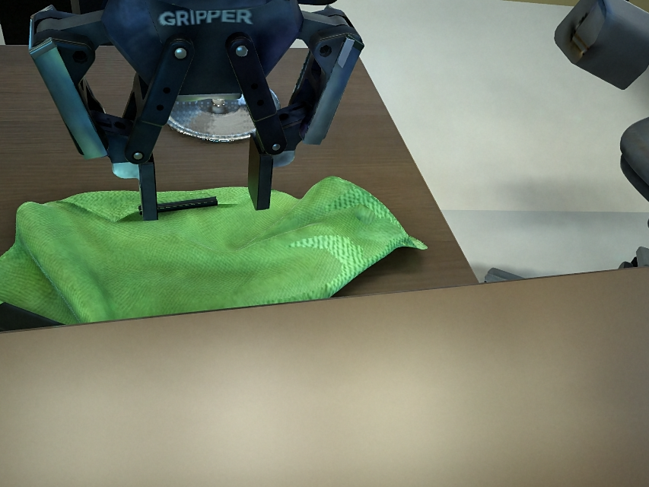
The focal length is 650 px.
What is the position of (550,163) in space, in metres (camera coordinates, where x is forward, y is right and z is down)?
(1.797, 0.627, -0.222)

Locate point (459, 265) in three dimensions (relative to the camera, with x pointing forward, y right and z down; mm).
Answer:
(426, 88, 14)

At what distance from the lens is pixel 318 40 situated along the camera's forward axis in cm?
29.0

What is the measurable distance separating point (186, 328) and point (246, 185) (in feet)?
0.845

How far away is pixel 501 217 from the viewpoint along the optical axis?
5.241 feet

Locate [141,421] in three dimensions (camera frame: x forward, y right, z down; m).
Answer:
(0.181, -0.051, 0.049)

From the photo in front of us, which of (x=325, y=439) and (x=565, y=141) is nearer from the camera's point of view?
(x=325, y=439)

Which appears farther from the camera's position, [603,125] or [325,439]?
[603,125]

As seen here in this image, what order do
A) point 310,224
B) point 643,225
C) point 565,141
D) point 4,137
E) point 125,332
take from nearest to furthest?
point 125,332 < point 310,224 < point 4,137 < point 643,225 < point 565,141

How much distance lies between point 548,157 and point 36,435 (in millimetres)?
1808

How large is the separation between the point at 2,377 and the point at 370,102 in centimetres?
41.9

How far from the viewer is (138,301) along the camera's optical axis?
1.144 ft

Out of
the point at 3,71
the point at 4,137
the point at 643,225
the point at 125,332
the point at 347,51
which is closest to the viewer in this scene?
the point at 125,332

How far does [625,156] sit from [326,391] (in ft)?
2.989

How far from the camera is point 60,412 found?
179mm

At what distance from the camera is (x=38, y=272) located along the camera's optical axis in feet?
1.210

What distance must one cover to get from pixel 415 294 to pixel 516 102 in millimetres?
1924

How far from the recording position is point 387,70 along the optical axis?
2039mm

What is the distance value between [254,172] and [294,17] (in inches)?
3.53

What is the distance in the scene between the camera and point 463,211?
1.594 meters

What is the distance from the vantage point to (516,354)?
0.707 feet

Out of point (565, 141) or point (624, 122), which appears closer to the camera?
point (565, 141)

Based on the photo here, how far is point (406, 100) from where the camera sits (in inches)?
75.92
